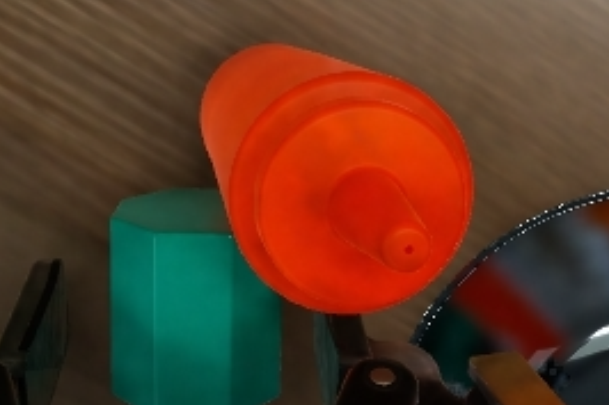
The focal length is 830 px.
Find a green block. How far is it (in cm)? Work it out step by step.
Location: (204, 369)
Opposite edges: (109, 304), (281, 304)
Size in the image = 281 − 109 = 172 px
Physical size ≈ 3.7 cm
Distance = focal length × physical size ÷ size in the image = 830 × 3.7 ÷ 172 = 17.9 cm
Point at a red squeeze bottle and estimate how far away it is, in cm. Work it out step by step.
Location: (312, 181)
Opposite edges: (227, 208), (457, 131)
Size in the image = √((457 − 227)² + (208 − 131)²) = 243 px
Physical size ≈ 3.3 cm
Distance = focal length × physical size ÷ size in the image = 830 × 3.3 ÷ 243 = 11.3 cm
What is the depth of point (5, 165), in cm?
20.2
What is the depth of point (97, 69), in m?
0.199
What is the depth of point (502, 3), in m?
0.198
